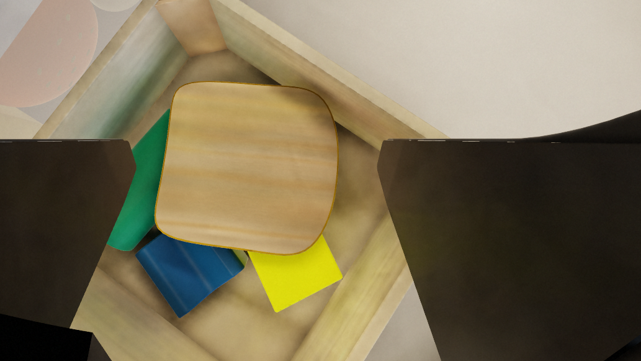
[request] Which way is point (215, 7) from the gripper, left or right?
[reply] Left.
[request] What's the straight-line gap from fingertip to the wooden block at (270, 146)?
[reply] 3.5 cm.
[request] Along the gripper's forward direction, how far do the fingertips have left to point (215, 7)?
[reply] 5.9 cm.
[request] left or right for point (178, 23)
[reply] Left.
